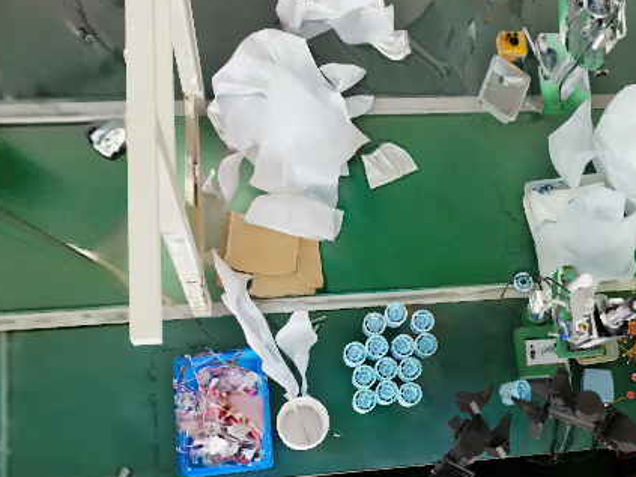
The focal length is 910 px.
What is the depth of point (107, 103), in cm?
231.8
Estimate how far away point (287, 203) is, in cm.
227.7
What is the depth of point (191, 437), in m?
2.140
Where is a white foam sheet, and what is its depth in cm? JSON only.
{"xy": [600, 214], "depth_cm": 236.2}
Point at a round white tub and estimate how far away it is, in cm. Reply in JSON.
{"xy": [292, 423], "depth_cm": 218.8}
